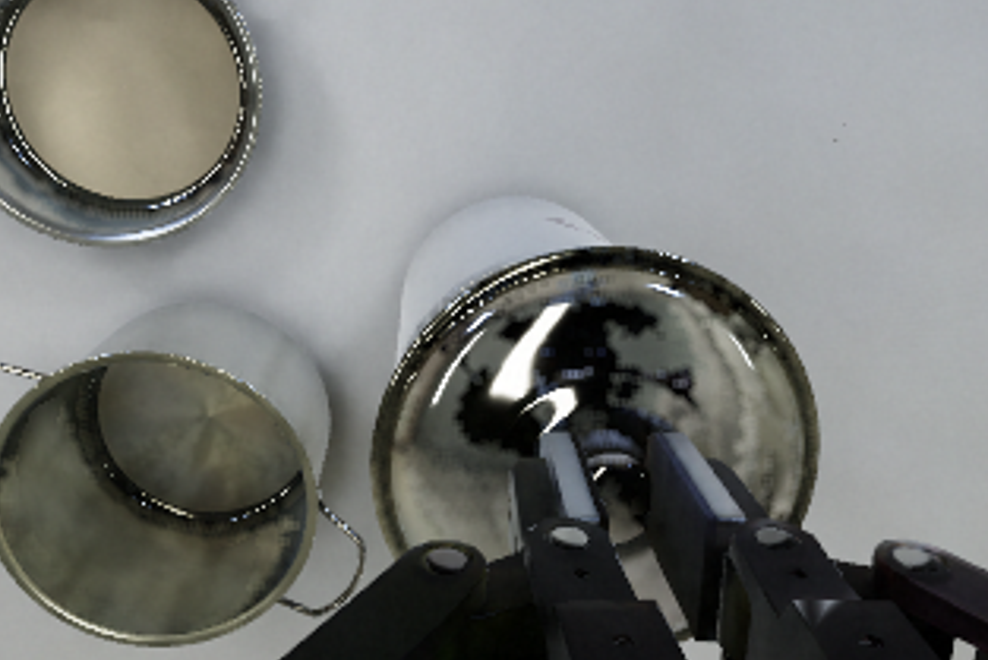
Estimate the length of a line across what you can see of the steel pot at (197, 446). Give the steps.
True size ≈ 9.8 cm
Opposite edges: (112, 335), (191, 643)
Apparent size = √((191 − 112)² + (643 − 335)²) = 318 px
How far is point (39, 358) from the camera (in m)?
0.303
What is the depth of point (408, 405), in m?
0.170
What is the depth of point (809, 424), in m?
0.177
